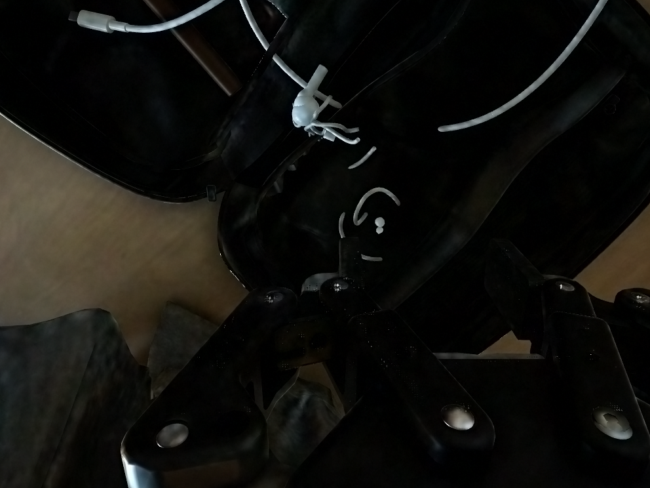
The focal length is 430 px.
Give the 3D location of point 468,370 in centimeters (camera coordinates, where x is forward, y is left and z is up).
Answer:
(9.3, -3.1, -2.7)

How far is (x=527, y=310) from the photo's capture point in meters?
0.133

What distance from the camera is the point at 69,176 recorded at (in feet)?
0.804

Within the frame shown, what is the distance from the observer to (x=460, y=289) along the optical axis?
249 mm

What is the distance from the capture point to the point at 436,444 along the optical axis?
0.070 meters

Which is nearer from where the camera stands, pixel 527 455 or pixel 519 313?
pixel 527 455

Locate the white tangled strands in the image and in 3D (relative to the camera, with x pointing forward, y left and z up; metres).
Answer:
(304, 106), at (0.207, 0.010, 0.067)

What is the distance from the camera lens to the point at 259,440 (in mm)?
76

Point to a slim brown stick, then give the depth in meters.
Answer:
[200, 44], 0.201 meters

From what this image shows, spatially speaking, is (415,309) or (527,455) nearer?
(527,455)

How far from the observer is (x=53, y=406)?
0.125 meters

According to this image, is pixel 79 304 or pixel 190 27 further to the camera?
pixel 79 304

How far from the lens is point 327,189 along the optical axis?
0.721ft

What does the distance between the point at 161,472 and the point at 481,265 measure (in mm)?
209

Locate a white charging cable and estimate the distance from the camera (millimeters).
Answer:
[95, 22], 199 millimeters

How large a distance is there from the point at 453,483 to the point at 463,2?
18.8 cm

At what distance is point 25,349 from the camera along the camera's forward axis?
0.455 ft

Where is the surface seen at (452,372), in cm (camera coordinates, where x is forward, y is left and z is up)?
(9.3, -2.7, -2.8)

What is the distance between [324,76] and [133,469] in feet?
0.608

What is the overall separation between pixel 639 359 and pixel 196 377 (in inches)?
4.54
